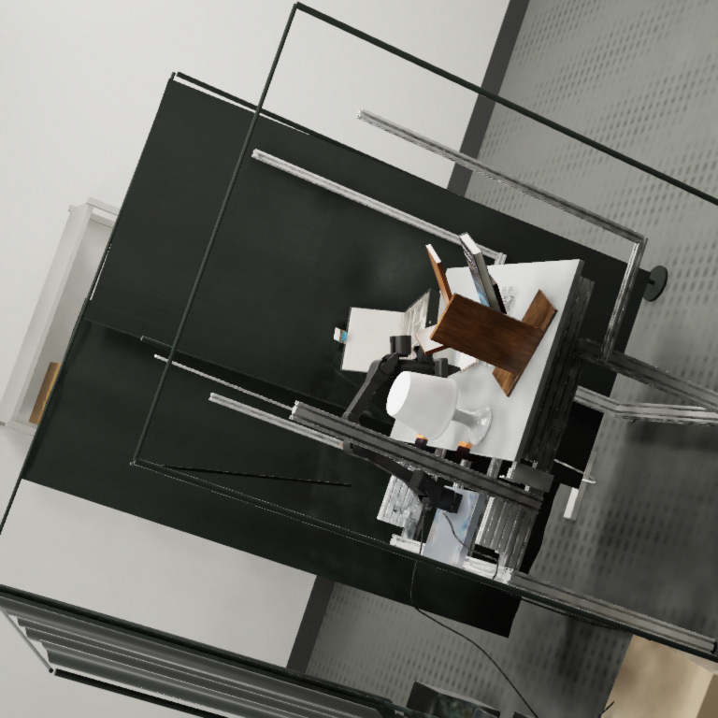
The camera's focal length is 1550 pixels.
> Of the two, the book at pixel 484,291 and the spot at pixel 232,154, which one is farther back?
The spot at pixel 232,154
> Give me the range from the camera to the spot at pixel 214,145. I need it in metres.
Around 5.06 m
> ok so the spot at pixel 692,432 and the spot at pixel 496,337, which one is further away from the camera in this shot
The spot at pixel 692,432
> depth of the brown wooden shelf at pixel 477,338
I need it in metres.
Around 4.43 m
